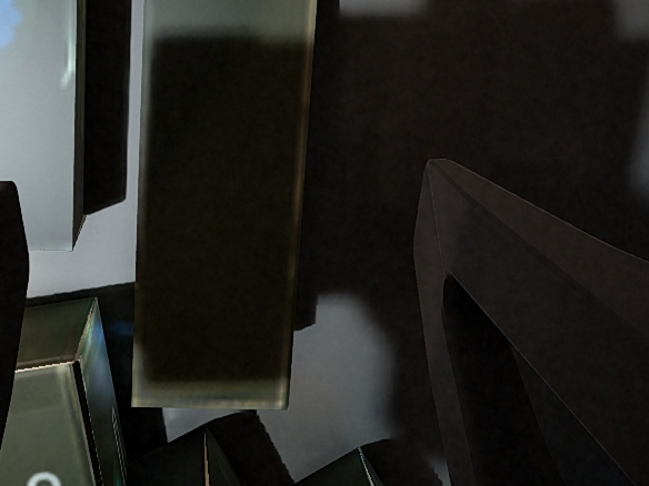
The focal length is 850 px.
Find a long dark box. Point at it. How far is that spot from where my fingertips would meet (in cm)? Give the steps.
Where the fingertips would meet: at (220, 212), depth: about 10.5 cm
Long dark box: at (239, 355), depth: about 18.4 cm
Forward = object depth - fingertip depth = 18.4 - 10.5 = 7.9 cm
Right of the fingertips: about 0.3 cm
Down from the fingertips: about 3.5 cm
Straight-line distance = sqrt(forward^2 + right^2 + down^2) = sqrt(7.9^2 + 0.3^2 + 3.5^2) = 8.6 cm
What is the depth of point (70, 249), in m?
0.18
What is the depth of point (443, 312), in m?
0.09
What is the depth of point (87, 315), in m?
0.21
